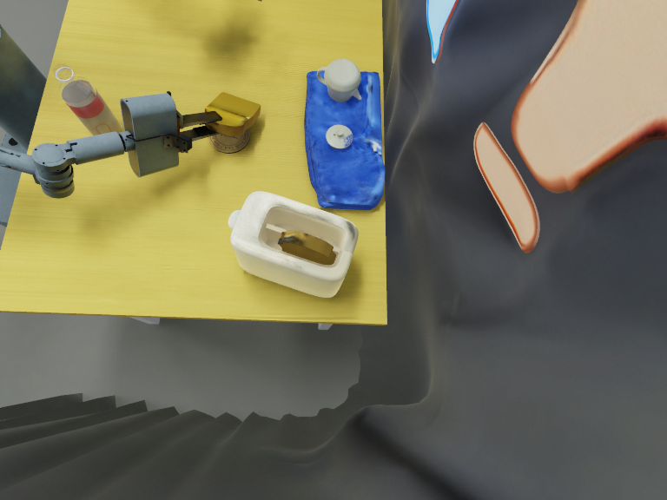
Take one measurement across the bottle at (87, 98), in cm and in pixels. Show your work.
Actual size ≈ 6.2 cm
Endpoints: (73, 111), (97, 91)
Size in the image = √((97 - 73)² + (111 - 91)²) = 31 px
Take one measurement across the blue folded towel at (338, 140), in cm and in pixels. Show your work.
Actual size ≈ 18.1 cm
Endpoints: (305, 142), (381, 138)
Size in the image = √((381 - 305)² + (142 - 138)²) = 76 px
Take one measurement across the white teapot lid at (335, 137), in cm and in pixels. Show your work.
Actual size ≈ 6.4 cm
Endpoints: (325, 137), (353, 137)
Size in the image = 353 - 325 = 28 px
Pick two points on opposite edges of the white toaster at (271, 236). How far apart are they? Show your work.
Actual size ≈ 24.1 cm
Endpoints: (228, 222), (349, 263)
Size in the image = √((349 - 228)² + (263 - 222)²) = 128 px
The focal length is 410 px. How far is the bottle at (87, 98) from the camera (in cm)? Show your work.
Distance = focal length · actual size / size in the image = 410 · 6.2 / 31 = 82.0 cm
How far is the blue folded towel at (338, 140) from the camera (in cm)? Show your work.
Distance = focal length · actual size / size in the image = 410 · 18.1 / 76 = 97.6 cm
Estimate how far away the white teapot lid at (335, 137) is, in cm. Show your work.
Distance = focal length · actual size / size in the image = 410 · 6.4 / 28 = 93.7 cm
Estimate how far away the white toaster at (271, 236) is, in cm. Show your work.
Distance = focal length · actual size / size in the image = 410 · 24.1 / 128 = 77.2 cm
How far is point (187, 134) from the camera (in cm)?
84.0
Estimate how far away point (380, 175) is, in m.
0.912
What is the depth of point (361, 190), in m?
0.899
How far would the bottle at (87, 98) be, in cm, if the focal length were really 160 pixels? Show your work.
Distance = focal length · actual size / size in the image = 160 · 6.2 / 31 = 32.0 cm
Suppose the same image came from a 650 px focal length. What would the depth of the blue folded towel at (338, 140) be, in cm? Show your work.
Distance = focal length · actual size / size in the image = 650 · 18.1 / 76 = 154.8 cm
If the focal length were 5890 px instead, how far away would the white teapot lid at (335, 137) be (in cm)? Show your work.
Distance = focal length · actual size / size in the image = 5890 · 6.4 / 28 = 1346.3 cm
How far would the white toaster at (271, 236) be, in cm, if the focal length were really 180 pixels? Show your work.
Distance = focal length · actual size / size in the image = 180 · 24.1 / 128 = 33.9 cm
